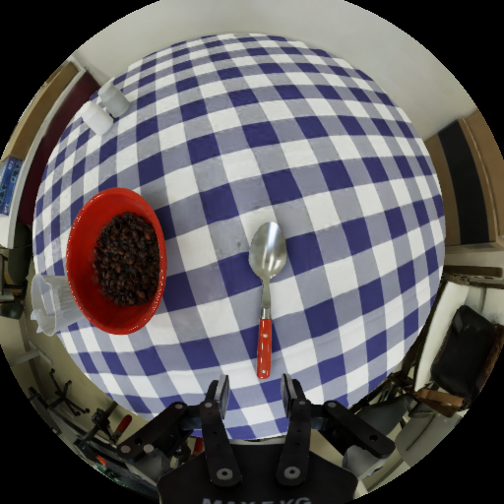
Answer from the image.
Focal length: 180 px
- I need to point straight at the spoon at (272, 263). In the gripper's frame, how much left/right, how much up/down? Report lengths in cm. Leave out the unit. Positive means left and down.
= -2.0, -10.3
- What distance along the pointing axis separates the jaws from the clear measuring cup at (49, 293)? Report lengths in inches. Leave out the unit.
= 0.7
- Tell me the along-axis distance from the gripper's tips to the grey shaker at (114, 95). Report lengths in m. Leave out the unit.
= 0.012
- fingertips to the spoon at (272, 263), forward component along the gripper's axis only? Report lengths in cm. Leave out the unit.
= 7.0
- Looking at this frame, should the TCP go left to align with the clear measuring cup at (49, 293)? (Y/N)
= Y
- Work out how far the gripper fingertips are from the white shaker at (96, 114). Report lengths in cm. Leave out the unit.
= 43.8
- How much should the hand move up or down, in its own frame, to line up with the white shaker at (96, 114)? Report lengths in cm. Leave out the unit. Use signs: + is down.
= -34.7
